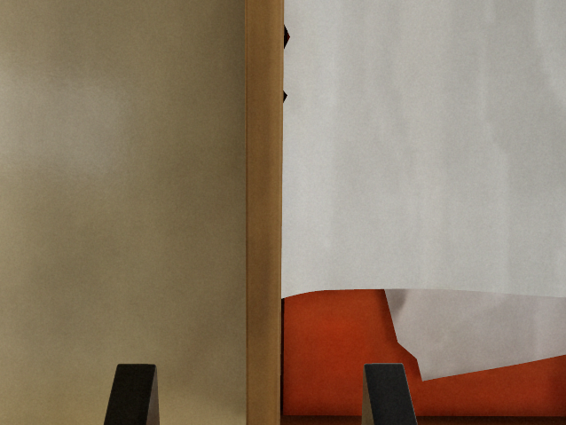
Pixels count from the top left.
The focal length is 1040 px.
camera-to-spot at pixel (469, 373) distance = 0.277 meters
the spot at pixel (225, 37) depth = 0.250 meters
the spot at pixel (446, 107) camera range = 0.247 meters
the spot at pixel (326, 381) depth from viewpoint = 0.276 meters
the spot at pixel (502, 376) distance to camera = 0.277 meters
depth reading for the spot at pixel (310, 334) = 0.271 meters
line length the spot at pixel (225, 37) to the spot at pixel (502, 376) = 0.115 meters
the spot at pixel (312, 358) camera depth = 0.274 meters
